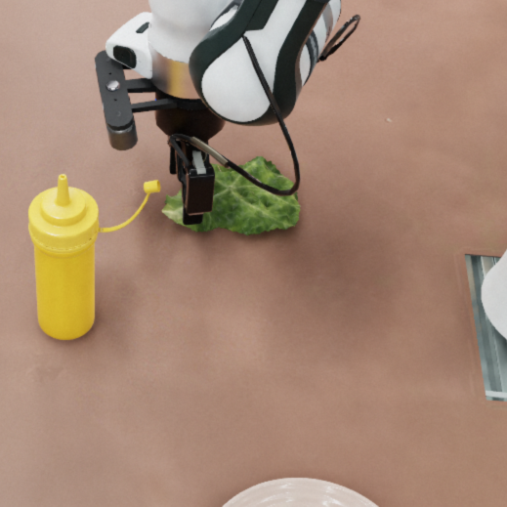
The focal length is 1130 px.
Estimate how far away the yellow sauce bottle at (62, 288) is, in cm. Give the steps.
True size ≈ 5.8 cm
Edges: (36, 289), (94, 288)
Size in pixels = √((94 - 36)² + (289 - 288)²) = 58 px
Distance = focal length × true size / size in pixels = 1130 × 5.8 / 58 = 113.0 cm
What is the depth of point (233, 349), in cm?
115.0
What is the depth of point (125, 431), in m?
1.075
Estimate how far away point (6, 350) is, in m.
1.138
